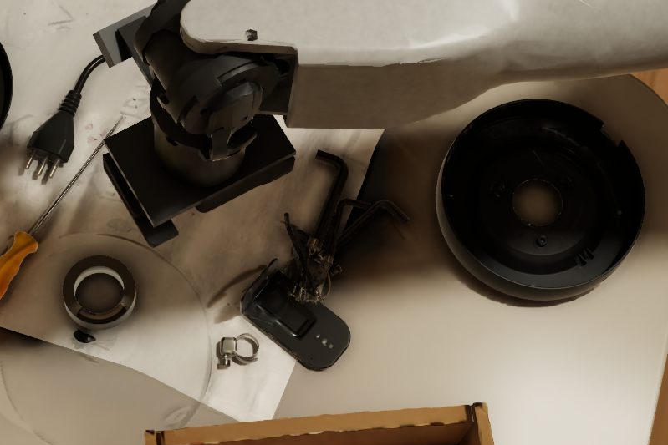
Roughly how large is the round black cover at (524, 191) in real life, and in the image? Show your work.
True size: about 15.4 cm
Endpoints: (447, 153), (632, 246)
Apparent size = sqrt((632 - 447)^2 + (246 - 153)^2) = 207 px
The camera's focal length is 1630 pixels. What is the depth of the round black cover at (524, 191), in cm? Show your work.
Distance from the camera = focal length * true size / apparent size = 1630 * 15.4 / 207 = 121.3 cm
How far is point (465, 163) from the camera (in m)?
1.231
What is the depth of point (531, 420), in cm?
117.0
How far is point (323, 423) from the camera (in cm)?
109.6
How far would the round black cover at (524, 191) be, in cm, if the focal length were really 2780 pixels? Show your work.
Distance from the camera = focal length * true size / apparent size = 2780 * 15.4 / 207 = 206.8 cm
